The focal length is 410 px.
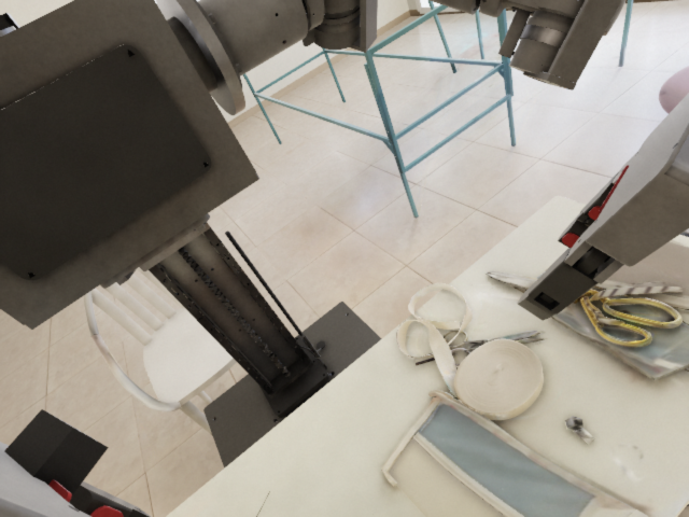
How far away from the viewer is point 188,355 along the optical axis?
133.6 centimetres

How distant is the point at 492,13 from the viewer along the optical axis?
1.512 ft

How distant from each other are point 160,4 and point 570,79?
483mm

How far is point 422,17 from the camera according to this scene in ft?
5.276

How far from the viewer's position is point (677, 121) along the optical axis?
0.360 metres

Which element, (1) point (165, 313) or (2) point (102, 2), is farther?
(1) point (165, 313)

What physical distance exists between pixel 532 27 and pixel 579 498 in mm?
498

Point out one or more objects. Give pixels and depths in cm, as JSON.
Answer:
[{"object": "gold handled scissors", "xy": [592, 315], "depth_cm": 55.2}, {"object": "white chair", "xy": [177, 363], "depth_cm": 133.1}, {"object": "small metallic fastener", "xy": [576, 424], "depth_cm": 47.8}, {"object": "metal scissors", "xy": [521, 339], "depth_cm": 58.2}]

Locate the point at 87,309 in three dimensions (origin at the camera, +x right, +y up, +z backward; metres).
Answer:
(-0.799, -0.159, -1.274)

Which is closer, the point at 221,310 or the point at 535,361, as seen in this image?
the point at 535,361

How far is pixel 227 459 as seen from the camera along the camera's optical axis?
1.033 m

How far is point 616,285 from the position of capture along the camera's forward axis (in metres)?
0.575

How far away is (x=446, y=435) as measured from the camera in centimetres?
52.3

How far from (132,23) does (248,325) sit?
66.3 centimetres

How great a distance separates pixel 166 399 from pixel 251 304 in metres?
0.532

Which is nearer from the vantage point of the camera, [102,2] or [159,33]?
[102,2]

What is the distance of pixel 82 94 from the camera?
400 millimetres

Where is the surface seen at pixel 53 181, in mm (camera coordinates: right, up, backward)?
(-296, 78, -417)
